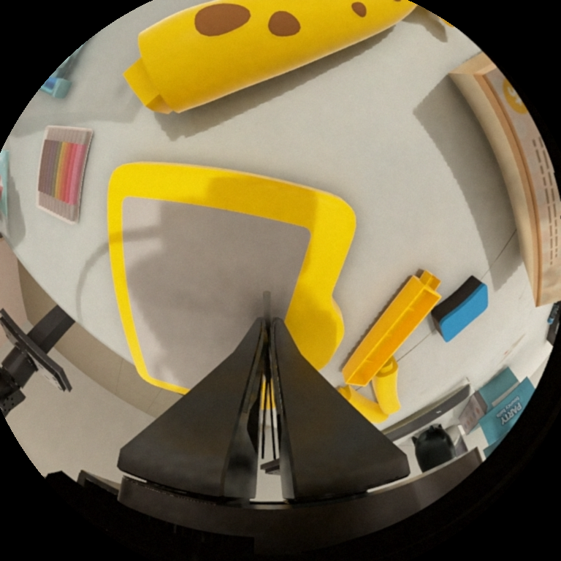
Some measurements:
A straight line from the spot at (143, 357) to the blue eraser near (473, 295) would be 24.5 centimeters long.
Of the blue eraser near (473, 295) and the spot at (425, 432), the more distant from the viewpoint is the spot at (425, 432).
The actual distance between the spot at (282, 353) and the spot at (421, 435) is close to 43.1 centimeters.
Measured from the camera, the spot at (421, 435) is 26.4 centimeters away.
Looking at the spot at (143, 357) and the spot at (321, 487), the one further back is the spot at (143, 357).
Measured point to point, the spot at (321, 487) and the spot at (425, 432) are 44.1 centimeters apart.
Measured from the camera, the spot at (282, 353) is 6.5 centimeters away.
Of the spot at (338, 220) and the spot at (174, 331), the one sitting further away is the spot at (174, 331).
